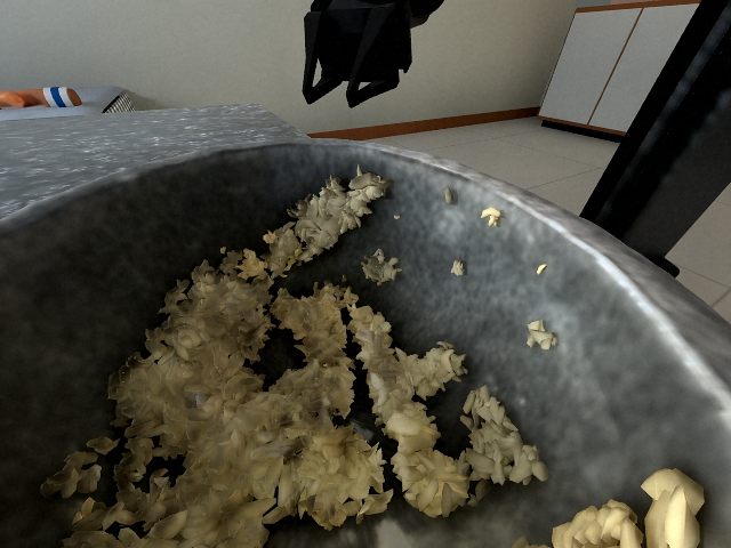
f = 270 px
> Pixel 234,338 is how far from the camera (cm)?
7.1 cm.
> Range to pixel 655,260 (cm)?
47.7 cm.
> Distance of pixel 300,375 from the lens (cm)?
6.5 cm.
> Which object has the greater depth, pixel 193,201 or pixel 600,193?
Pixel 600,193.
> I'd like the distance from the camera to pixel 55,265. Answer in cm.
4.4 cm.
> Where along the depth axis is pixel 182,365, counting from the camera (cm)?
5.9 cm.
